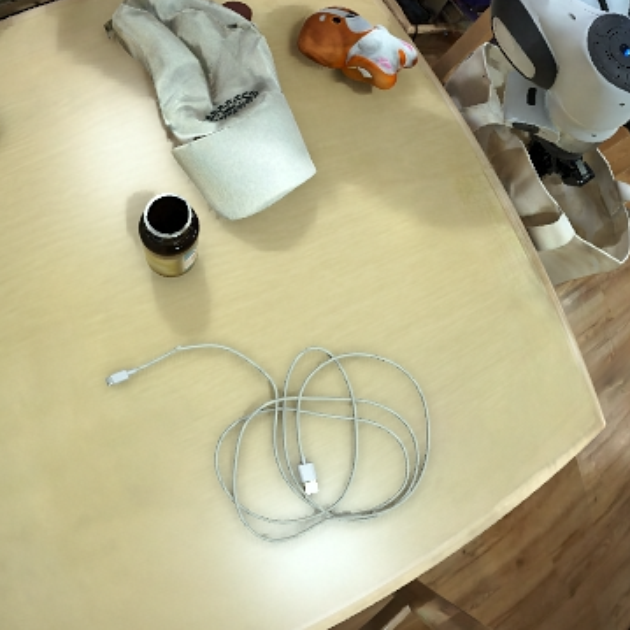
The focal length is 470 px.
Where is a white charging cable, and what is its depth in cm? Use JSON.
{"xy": [307, 479], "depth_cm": 37.8}
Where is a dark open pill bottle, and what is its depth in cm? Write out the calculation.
Location: (172, 218)
Endpoints: (138, 235), (197, 235)
Size in pixels = 197 − 138 = 59 px
Real size ≈ 4.5 cm
Distance = focal length × real size ÷ size in pixels = 470 × 4.5 ÷ 59 = 35.8 cm
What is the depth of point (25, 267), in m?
0.373
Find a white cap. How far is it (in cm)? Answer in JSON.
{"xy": [229, 64], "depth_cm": 43.0}
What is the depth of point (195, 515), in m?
0.358
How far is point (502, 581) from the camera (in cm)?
115.8
